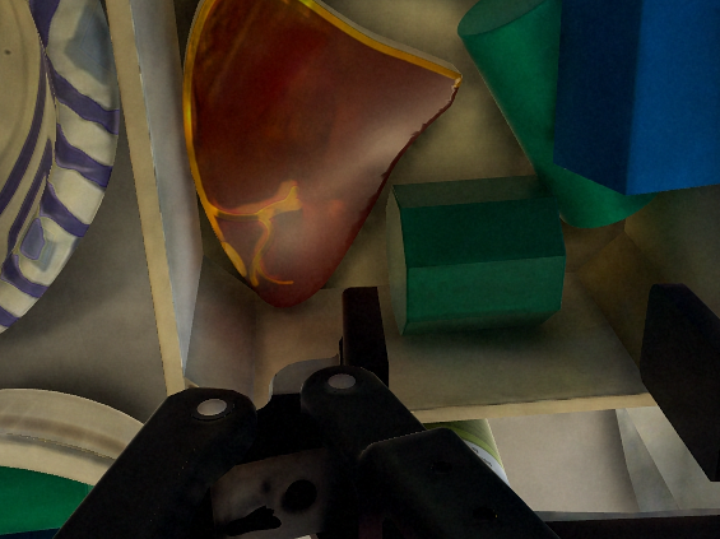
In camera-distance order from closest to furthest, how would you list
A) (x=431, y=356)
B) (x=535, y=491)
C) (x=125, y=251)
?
1. (x=431, y=356)
2. (x=125, y=251)
3. (x=535, y=491)

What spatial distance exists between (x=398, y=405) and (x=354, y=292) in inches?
1.86

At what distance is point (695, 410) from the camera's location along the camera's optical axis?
0.466 ft

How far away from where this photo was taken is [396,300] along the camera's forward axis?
0.216 m

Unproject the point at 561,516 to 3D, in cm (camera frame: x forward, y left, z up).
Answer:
(9.5, -2.3, -2.9)

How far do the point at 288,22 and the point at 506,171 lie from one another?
0.075 metres

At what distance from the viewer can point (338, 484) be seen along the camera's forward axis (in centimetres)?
11.8

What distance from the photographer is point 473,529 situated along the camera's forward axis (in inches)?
3.21

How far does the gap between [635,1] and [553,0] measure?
27 millimetres

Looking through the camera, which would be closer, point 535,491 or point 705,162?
point 705,162

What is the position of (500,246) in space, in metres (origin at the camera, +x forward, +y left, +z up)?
(0.196, -0.034, 0.005)

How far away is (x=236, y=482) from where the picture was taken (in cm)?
11.1

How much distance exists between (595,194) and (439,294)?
46 mm

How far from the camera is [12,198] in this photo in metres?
0.206

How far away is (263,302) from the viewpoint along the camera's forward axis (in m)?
0.233

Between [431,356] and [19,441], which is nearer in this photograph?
[19,441]

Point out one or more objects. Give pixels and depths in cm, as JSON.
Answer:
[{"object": "reddish-brown toy", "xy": [283, 86], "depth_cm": 19.3}, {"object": "green block", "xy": [514, 260], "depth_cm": 19.5}]

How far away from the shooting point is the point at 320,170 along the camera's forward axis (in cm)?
20.6
